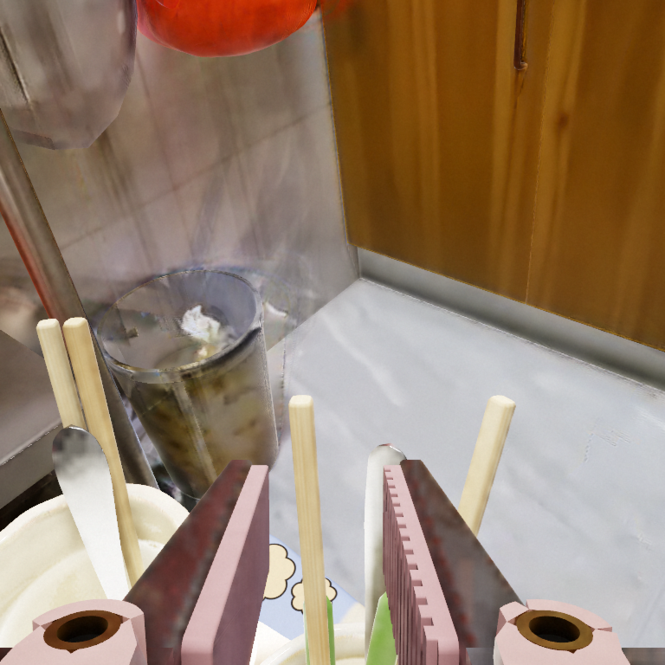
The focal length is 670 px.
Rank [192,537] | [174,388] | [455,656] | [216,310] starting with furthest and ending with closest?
[216,310] → [174,388] → [192,537] → [455,656]

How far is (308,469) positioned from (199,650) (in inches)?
4.56

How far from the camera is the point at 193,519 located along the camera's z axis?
92mm

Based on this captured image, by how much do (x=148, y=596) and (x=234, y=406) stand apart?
91.2cm

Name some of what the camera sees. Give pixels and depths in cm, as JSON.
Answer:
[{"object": "silver fork", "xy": [92, 472], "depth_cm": 22.4}, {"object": "cylindrical container", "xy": [217, 382], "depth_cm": 92.3}, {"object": "wooden chopstick", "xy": [305, 474], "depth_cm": 18.0}]

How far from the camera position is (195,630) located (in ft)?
0.215

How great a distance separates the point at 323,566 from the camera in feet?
0.630

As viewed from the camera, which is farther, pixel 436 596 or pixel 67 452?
pixel 67 452

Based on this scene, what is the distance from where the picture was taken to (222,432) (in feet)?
3.243

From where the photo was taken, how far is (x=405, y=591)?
0.270ft

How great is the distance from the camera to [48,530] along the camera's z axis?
0.786 ft

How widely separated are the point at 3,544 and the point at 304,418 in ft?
0.428

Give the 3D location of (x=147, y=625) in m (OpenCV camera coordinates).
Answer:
(-0.018, 0.028, 0.065)

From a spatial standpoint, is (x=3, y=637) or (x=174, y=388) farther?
(x=174, y=388)

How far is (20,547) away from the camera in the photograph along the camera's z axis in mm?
234

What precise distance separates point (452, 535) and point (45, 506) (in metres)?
0.197

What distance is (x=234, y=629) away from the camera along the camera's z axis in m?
0.077

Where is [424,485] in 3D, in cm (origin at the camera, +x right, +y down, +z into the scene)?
(1.5, 2.4, 10.5)
